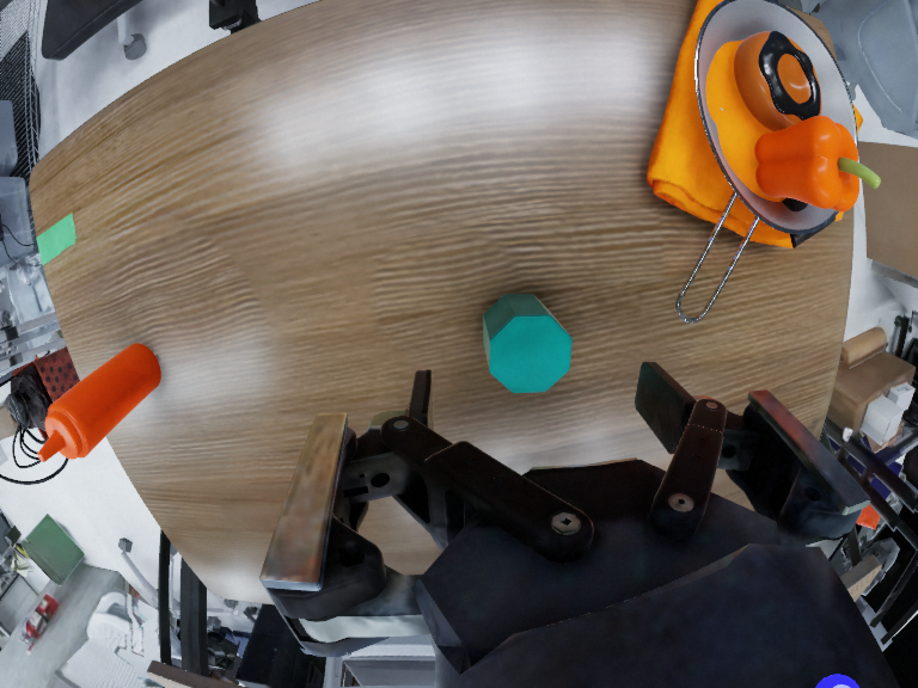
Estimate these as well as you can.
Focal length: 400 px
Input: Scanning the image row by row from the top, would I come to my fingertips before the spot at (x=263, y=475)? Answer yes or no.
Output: Yes.
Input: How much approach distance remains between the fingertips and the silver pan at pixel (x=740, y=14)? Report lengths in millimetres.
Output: The silver pan at pixel (x=740, y=14) is 22 millimetres ahead.
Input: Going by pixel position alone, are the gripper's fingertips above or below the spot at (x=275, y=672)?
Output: The gripper's fingertips appear above the spot at (x=275, y=672) in the picture.
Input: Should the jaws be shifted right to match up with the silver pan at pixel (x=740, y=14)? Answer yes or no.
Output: yes
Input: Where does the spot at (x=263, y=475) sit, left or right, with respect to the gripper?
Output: left
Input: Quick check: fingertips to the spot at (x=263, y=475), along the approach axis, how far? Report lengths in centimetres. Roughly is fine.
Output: Close to 5 centimetres.
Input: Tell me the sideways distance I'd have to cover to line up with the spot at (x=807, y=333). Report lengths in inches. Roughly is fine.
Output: Maybe 9 inches right.
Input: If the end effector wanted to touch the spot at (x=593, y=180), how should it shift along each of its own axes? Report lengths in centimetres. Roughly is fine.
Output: Using the gripper's own axes, the move from the fingertips to the spot at (x=593, y=180) is 4 centimetres right, 8 centimetres up and 5 centimetres forward.
